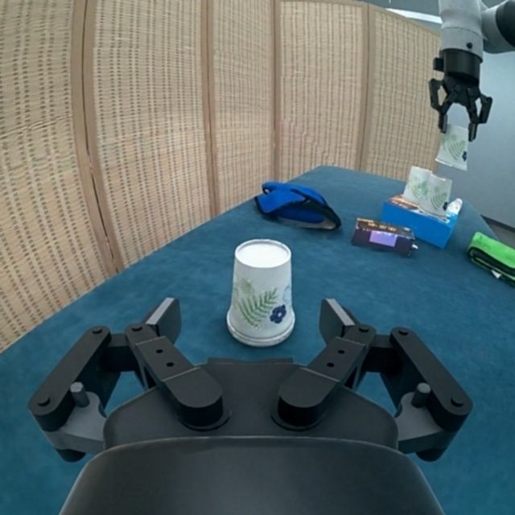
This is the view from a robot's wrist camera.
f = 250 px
[INFO] fingertip distance (point column 461, row 267): 43.8 centimetres
[INFO] the paper cup near column 261, row 279 separation from fingertips: 5.6 centimetres
[INFO] in-hand camera vertical offset from the tool axis to the blue cloth near column 297, row 209: up by 5.3 centimetres
